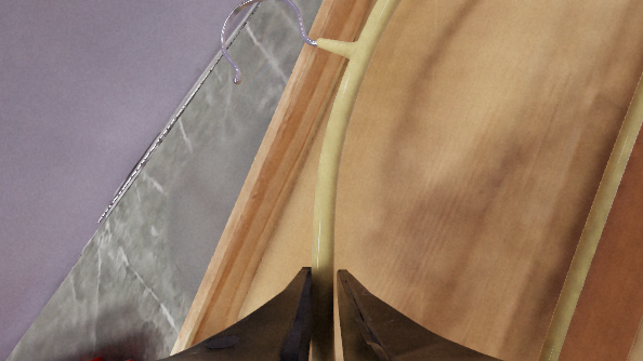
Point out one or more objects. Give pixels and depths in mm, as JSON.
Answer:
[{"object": "yellow hanger", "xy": [326, 258], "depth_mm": 97}]

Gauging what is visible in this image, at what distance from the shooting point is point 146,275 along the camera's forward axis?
272mm

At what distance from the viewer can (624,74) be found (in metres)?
0.140

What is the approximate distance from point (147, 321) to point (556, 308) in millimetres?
356

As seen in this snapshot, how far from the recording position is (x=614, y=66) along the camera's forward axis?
0.467 ft

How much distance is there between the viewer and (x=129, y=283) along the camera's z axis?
0.920 ft

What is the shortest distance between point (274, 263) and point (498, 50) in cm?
25.4

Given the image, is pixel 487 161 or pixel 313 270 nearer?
pixel 313 270

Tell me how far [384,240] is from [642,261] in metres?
0.123

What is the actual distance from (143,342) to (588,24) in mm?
495

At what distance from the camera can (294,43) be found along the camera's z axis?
253 millimetres

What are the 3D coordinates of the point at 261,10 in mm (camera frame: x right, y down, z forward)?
(-74, -212, 283)

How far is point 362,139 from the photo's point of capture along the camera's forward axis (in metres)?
0.196

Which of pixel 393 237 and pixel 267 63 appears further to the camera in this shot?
pixel 267 63

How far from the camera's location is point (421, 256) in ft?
0.533

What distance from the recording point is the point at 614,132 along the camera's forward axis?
0.447 feet

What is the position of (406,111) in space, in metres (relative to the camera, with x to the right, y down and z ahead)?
(0.072, -0.058, 0.186)

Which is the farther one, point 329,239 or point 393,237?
point 393,237
